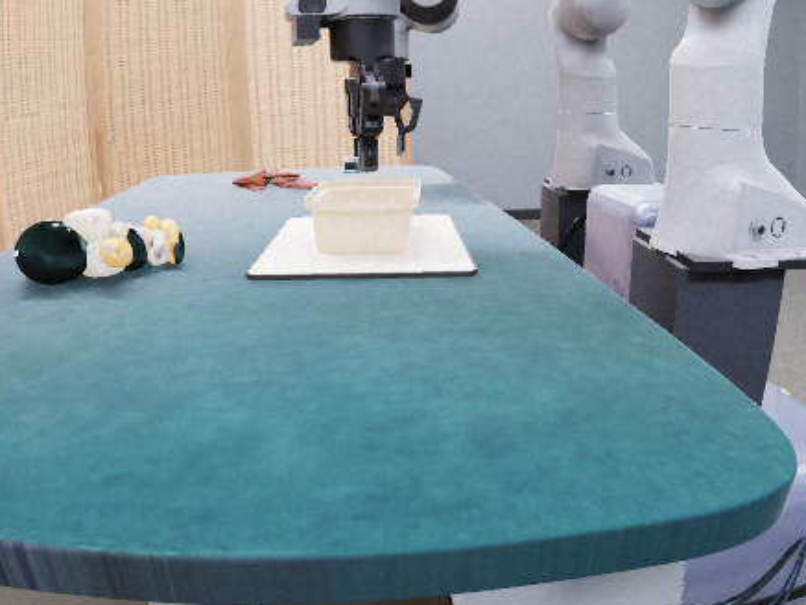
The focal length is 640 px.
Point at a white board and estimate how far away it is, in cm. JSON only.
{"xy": [296, 262], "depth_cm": 64.1}
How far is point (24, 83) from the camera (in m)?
1.324
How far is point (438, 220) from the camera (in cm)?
83.8
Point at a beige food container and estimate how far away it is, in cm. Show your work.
Pixel: (342, 213)
Edges: (312, 216), (411, 216)
Span in pixels = 411 − 312 = 99 px
Physical span ≈ 10.2 cm
Distance from the camera = focal length × physical span / span in pixels = 640 × 10.2 / 99 = 65.9 cm
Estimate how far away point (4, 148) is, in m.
1.266
